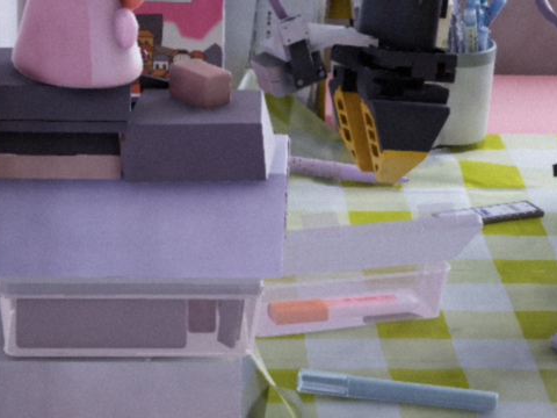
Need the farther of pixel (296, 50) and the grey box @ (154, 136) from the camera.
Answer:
Pixel (296, 50)
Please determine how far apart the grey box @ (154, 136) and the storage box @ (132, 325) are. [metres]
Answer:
~0.13m
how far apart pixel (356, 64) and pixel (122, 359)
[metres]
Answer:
~0.31m
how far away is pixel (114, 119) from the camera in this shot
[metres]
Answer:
~1.39m
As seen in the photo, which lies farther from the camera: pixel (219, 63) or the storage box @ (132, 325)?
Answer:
Pixel (219, 63)
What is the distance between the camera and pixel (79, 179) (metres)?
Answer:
~1.43m
